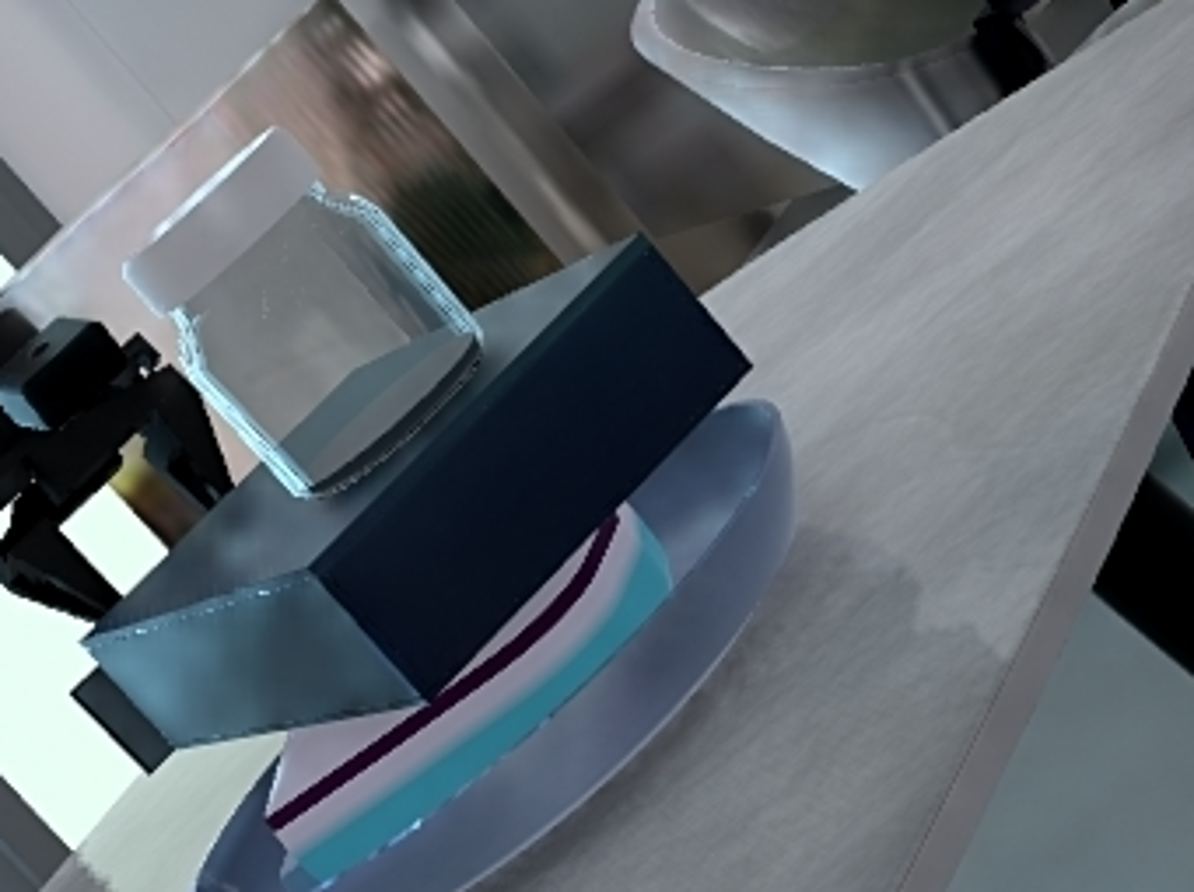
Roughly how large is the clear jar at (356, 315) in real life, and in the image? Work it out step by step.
Actual size: about 7.8 cm
Endpoints: (233, 426), (423, 256)
Apparent size = sqrt((423 - 233)^2 + (426 - 256)^2) = 255 px
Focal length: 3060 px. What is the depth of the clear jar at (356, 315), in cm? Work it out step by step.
Distance = focal length * actual size / apparent size = 3060 * 7.8 / 255 = 93.6 cm
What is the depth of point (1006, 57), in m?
2.069
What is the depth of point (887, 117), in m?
2.144
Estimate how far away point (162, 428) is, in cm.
123.3
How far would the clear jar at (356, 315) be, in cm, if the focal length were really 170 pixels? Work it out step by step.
Distance = focal length * actual size / apparent size = 170 * 7.8 / 255 = 5.2 cm
